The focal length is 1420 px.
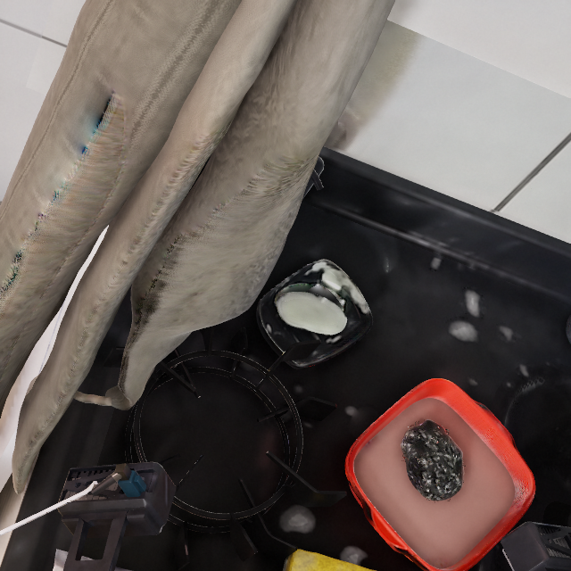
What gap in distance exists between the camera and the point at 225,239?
0.718m

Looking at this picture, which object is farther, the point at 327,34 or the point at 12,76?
the point at 12,76

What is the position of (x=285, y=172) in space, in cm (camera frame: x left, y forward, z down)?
(0.0, 64.5, -5.1)

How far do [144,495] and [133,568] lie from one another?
0.239m

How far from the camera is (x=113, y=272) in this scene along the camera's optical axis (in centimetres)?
76.1

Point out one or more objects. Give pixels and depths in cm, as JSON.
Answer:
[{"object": "black stove grate", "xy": [322, 500], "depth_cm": 110.3}, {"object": "gray towel", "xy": [305, 67], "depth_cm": 58.6}, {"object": "steel wool scourer", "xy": [442, 468], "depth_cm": 116.0}]

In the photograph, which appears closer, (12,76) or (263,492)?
(263,492)

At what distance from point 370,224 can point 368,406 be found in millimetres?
173

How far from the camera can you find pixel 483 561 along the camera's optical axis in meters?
1.214

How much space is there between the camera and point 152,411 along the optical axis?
1147 mm

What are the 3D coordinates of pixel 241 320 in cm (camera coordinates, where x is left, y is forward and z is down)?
(3.7, 120.4, 3.0)

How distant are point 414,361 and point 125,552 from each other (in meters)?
0.311

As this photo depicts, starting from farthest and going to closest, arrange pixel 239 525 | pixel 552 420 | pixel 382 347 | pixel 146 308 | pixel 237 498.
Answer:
pixel 552 420, pixel 382 347, pixel 237 498, pixel 239 525, pixel 146 308

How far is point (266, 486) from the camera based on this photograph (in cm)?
115.4

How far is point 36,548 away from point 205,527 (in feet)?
0.438

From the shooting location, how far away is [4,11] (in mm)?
1164

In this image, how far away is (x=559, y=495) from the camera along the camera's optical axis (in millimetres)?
1354

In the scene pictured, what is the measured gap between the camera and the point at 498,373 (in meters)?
1.266
